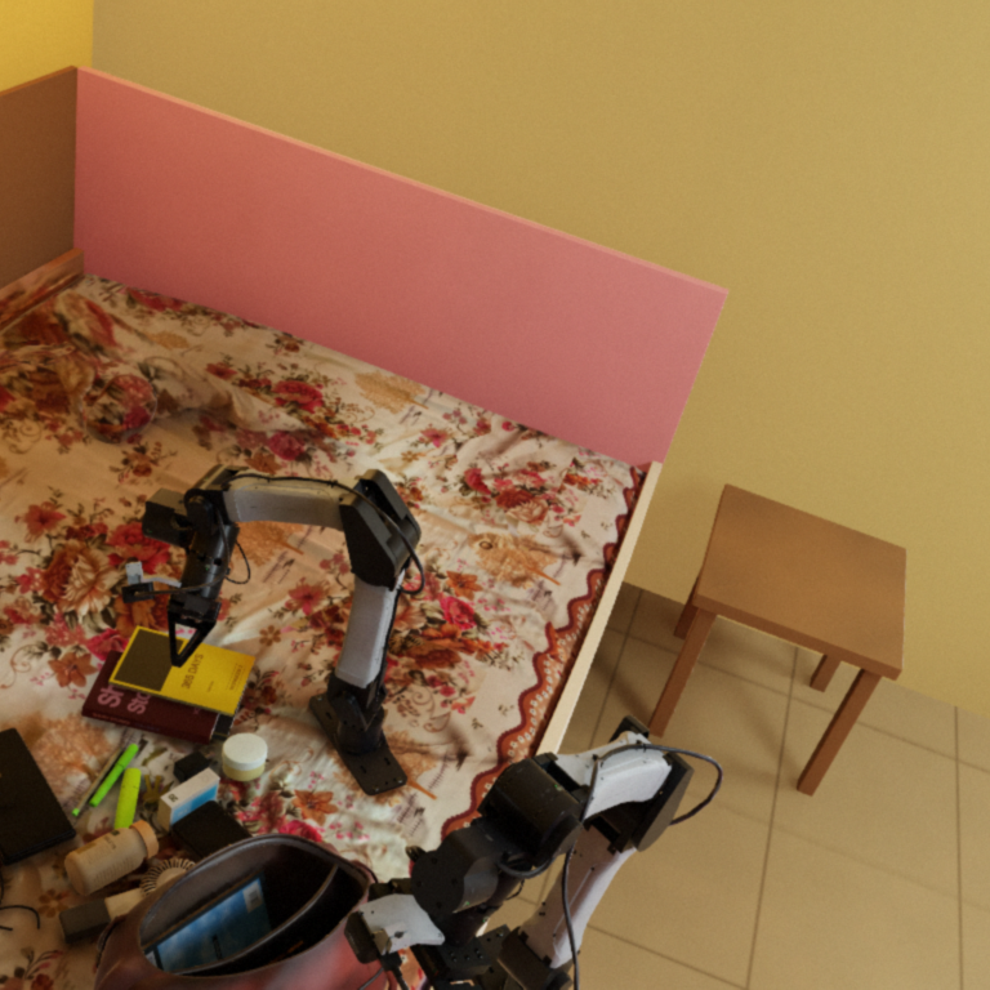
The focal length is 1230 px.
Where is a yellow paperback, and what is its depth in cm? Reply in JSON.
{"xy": [228, 670], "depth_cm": 184.2}
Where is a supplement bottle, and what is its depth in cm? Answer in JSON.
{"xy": [106, 868], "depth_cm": 152.1}
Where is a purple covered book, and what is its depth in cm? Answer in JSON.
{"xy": [105, 704], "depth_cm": 174.1}
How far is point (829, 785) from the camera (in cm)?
253.8
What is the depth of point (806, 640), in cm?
227.4
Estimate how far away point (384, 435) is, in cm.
244.0
